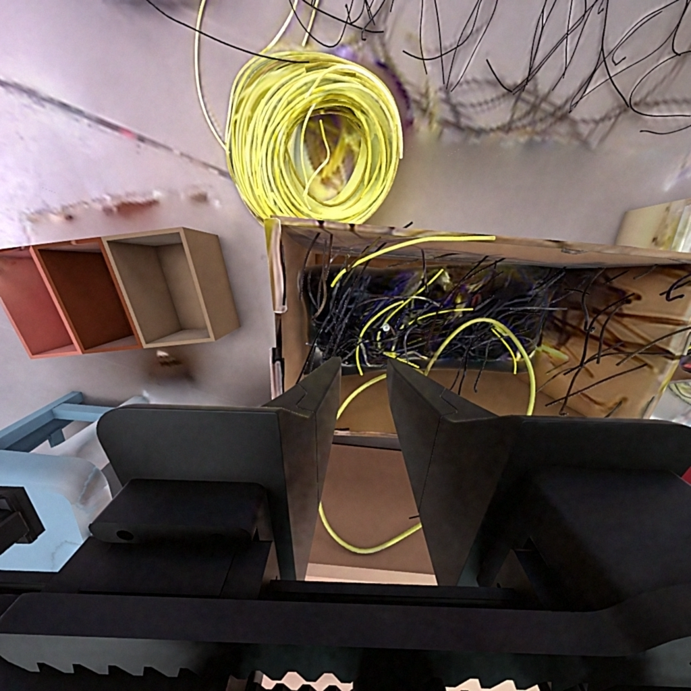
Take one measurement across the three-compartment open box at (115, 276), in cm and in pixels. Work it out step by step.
True size ≈ 17.5 cm
Edge pixels: (111, 235), (124, 350)
Size in the image = sqrt((124 - 111)^2 + (350 - 235)^2) = 116 px
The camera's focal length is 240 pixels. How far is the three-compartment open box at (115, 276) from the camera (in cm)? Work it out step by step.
Depth = focal length * true size / size in the image = 240 * 17.5 / 116 = 36.2 cm
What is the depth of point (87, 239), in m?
0.35
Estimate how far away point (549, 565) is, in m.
0.03
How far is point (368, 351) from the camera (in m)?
0.34
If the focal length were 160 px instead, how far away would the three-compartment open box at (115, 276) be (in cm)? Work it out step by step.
Depth = focal length * true size / size in the image = 160 * 17.5 / 116 = 24.1 cm
